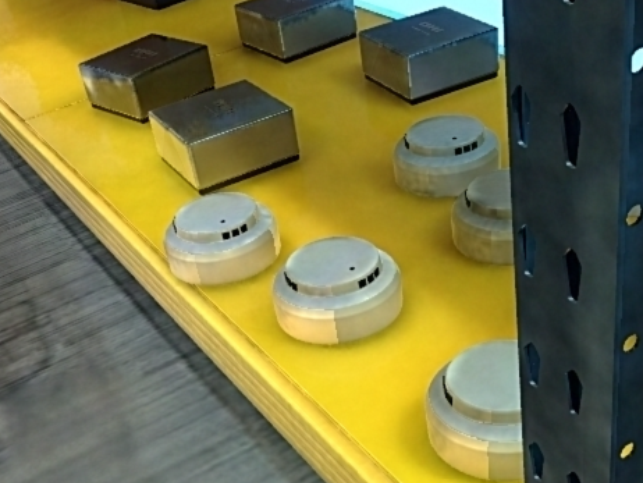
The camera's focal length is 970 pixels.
1. How wide must the gripper open to fit around the dark grey block at 437,52? Tell me briefly.
Roughly 154 mm.
2. What distance separates the dark metallic block at 135,64 from the camera? Tell me briefly.
1097 mm or so.
